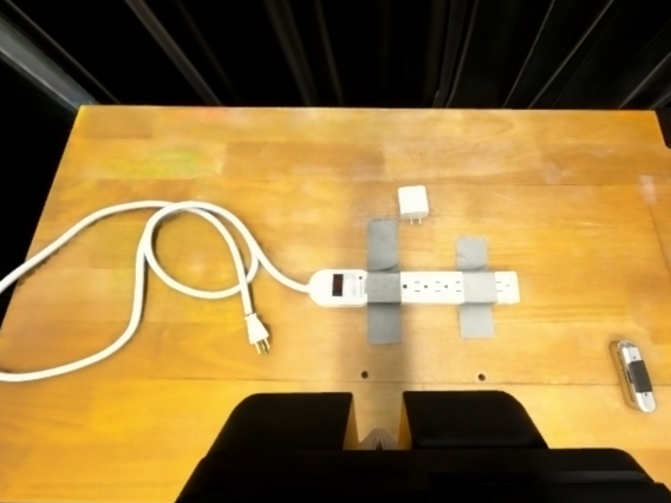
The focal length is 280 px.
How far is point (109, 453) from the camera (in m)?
0.35
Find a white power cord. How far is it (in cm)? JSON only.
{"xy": [169, 209], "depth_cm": 41.4}
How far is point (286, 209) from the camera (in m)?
0.44
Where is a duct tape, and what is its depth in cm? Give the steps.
Position in the image: (476, 268)
Edges: (475, 237), (479, 337)
Apparent size = √((479 − 475)² + (337 − 237)²) = 100 px
Physical size ≈ 15.0 cm
Distance from the camera = focal length × physical size ÷ apparent size = 280 × 15.0 ÷ 100 = 42.0 cm
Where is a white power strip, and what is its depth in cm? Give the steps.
Position in the image: (431, 286)
Edges: (401, 288), (462, 288)
Apparent size = 462 − 401 = 61 px
Physical size ≈ 8.4 cm
Distance from the camera = focal length × physical size ÷ apparent size = 280 × 8.4 ÷ 61 = 38.6 cm
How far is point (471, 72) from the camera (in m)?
0.45
